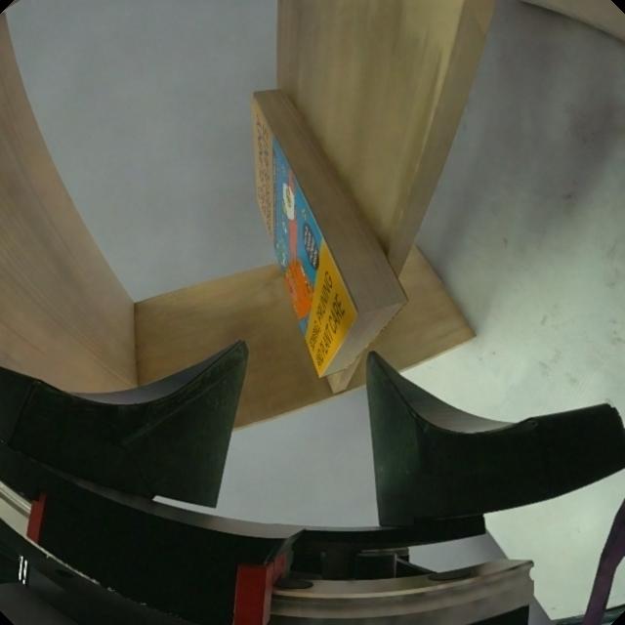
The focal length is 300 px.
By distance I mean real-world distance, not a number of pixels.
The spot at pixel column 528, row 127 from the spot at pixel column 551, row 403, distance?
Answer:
about 28.5 centimeters
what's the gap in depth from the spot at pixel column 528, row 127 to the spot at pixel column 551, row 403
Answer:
about 5.7 centimeters
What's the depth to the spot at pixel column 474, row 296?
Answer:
about 34.1 centimeters
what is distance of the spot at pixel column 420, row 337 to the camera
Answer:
about 34.5 centimeters
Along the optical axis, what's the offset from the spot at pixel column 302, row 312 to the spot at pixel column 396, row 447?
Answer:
about -14.7 centimeters
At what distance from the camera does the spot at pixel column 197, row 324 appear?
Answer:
about 33.8 centimeters
